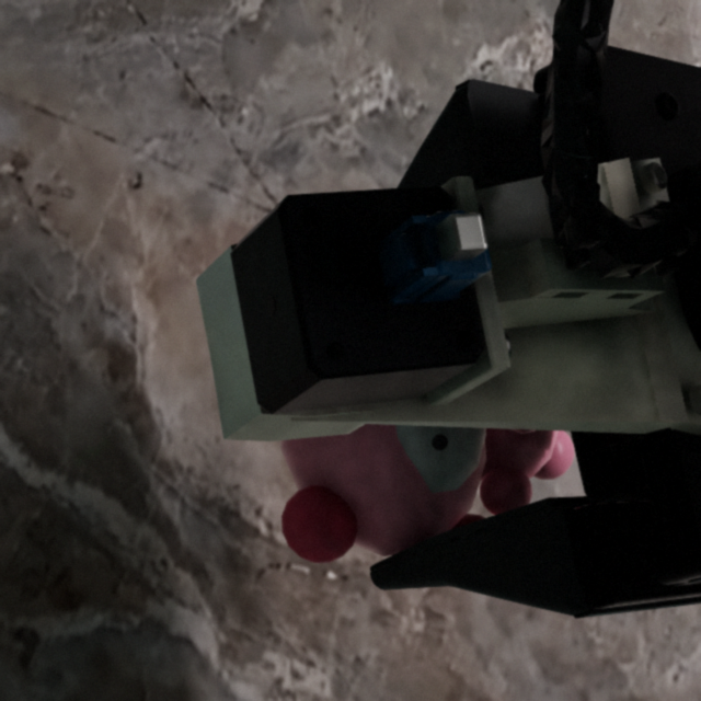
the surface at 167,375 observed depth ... 20.5 inches
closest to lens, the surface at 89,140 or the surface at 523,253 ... the surface at 523,253
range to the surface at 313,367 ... 12.2 inches
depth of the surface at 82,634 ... 19.5 inches
